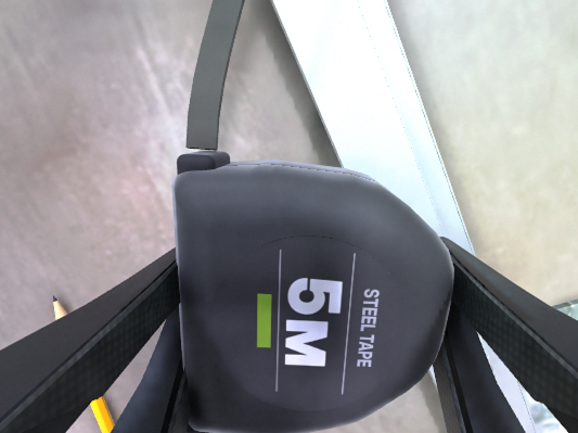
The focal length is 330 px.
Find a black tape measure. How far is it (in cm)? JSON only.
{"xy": [285, 262], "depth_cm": 6.7}
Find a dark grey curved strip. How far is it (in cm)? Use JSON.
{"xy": [220, 40], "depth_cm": 8.0}
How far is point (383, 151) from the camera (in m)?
0.14
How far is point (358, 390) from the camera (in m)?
0.07
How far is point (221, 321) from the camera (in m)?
0.07
